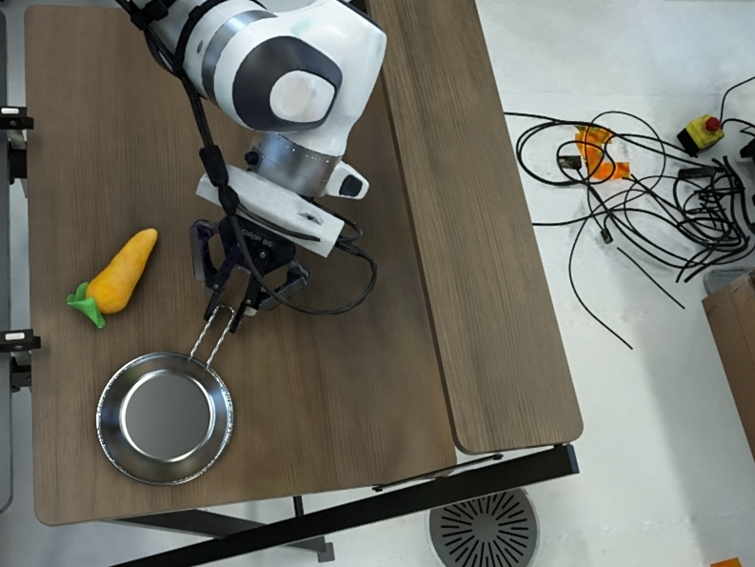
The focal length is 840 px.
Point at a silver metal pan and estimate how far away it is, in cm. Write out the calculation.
Position in the image: (164, 425)
Edges: (151, 353), (218, 458)
Apparent size = √((218 − 151)² + (458 − 353)²) = 125 px
Actual size ≈ 13.0 cm
Depth = focal length × actual size / apparent size = 840 × 13.0 / 125 = 87.4 cm
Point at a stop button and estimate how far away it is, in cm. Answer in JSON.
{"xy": [695, 142], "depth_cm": 212.9}
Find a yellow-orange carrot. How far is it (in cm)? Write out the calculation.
Position in the image: (119, 281)
Edges: (83, 313), (153, 247)
Apparent size = √((153 − 83)² + (313 − 247)²) = 96 px
Actual size ≈ 10.8 cm
Depth = focal length × actual size / apparent size = 840 × 10.8 / 96 = 94.5 cm
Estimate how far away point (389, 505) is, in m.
0.965
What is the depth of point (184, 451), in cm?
84.4
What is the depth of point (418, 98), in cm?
96.1
